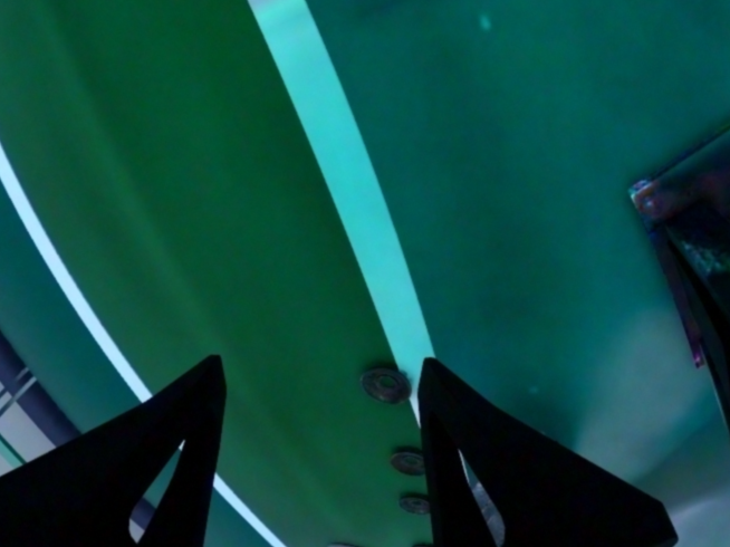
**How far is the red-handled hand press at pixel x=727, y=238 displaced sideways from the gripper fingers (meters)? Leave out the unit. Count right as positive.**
+0.177

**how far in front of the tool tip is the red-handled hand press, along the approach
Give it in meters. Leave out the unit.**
0.033

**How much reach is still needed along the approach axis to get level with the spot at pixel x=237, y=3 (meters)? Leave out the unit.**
0.161

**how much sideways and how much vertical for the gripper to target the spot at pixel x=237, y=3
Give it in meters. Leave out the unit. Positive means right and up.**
(-0.050, +0.116)

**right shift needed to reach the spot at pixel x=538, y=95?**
Yep

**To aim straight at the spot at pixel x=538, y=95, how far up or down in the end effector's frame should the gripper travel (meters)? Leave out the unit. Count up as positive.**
+0.073

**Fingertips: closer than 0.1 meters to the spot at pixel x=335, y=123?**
Nope

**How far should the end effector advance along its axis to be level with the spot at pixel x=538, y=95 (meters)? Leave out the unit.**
0.108

